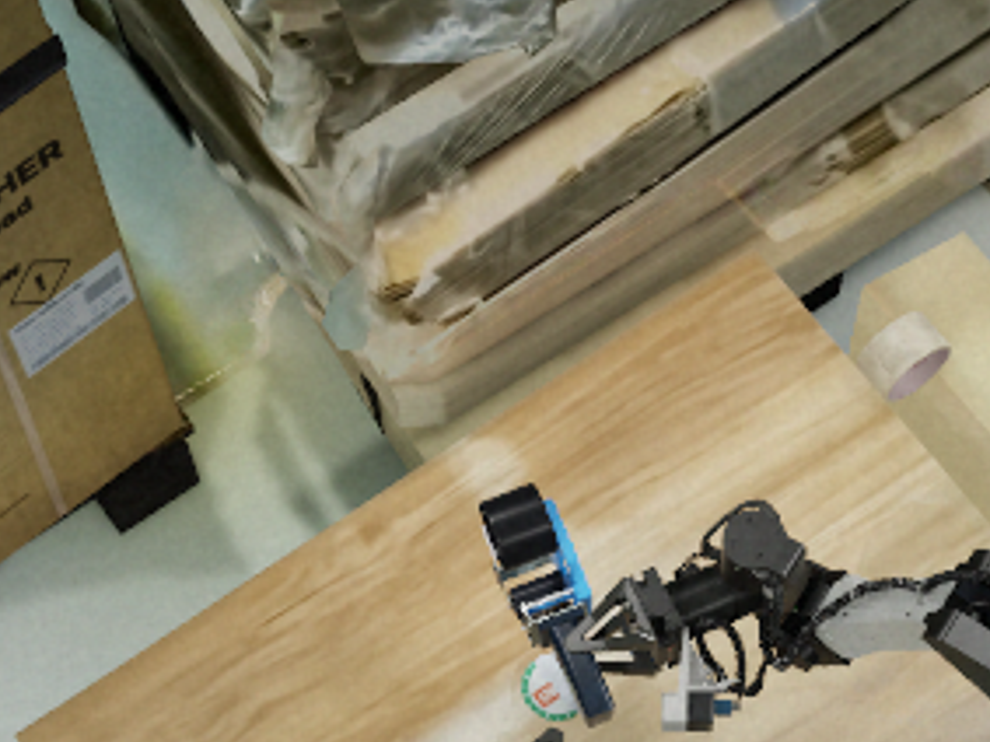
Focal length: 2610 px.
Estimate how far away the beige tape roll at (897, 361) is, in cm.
251.7
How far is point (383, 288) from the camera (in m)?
2.85
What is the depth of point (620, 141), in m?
2.82
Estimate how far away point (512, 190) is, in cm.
282.7
